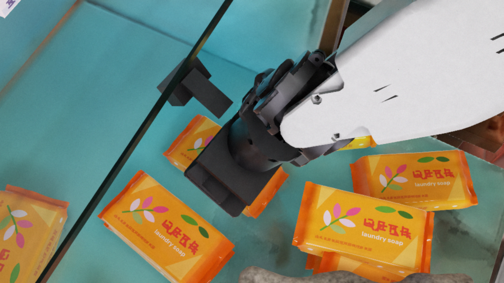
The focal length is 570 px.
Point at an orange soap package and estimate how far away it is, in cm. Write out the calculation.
Position in the image: (140, 226)
Endpoints: (120, 192), (214, 271)
Size in the image = sqrt((214 - 120)^2 + (271 - 192)^2) = 123 px
Actual size ≈ 12.7 cm
Distance from the camera = focal length * actual size / size in the image = 570 * 12.7 / 123 = 58.9 cm
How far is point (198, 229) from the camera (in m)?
0.56
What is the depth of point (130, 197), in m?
0.57
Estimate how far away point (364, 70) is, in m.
0.36
